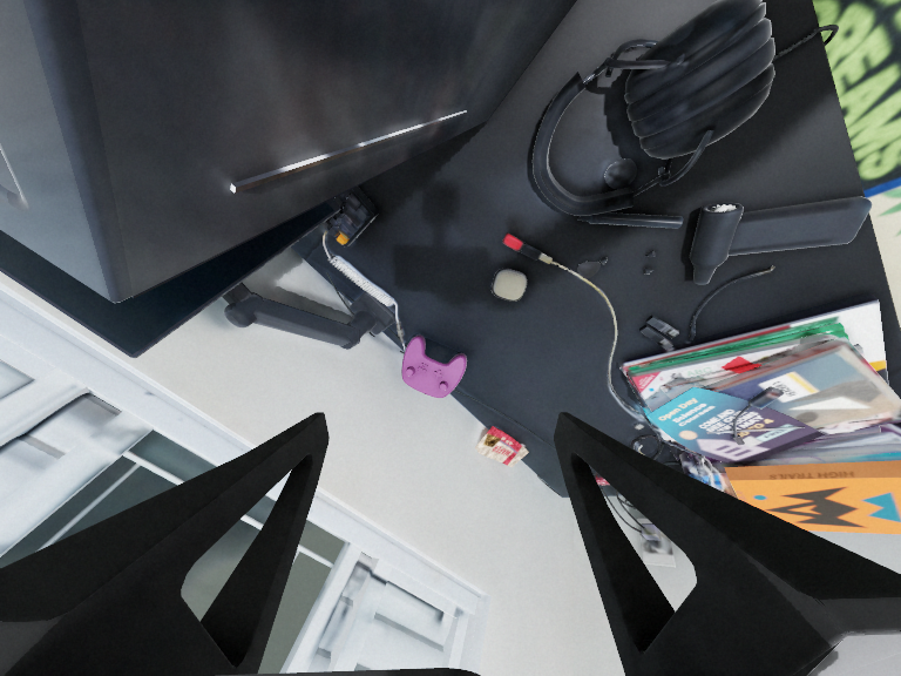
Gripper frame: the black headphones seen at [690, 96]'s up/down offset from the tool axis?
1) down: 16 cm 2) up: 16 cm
2)
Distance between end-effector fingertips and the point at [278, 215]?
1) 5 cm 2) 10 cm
2)
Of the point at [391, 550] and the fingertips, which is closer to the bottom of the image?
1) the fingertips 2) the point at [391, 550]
2)
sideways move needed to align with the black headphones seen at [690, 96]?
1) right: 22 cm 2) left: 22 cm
1)
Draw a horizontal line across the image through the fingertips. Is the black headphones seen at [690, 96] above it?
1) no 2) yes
2)
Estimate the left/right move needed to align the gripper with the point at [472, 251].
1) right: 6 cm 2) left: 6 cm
1)
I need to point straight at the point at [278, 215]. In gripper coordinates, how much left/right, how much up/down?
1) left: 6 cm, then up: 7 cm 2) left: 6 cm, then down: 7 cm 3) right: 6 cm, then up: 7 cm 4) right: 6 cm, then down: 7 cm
1)
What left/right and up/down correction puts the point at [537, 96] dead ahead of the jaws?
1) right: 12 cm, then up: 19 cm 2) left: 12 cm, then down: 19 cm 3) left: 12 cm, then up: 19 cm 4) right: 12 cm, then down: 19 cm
1)
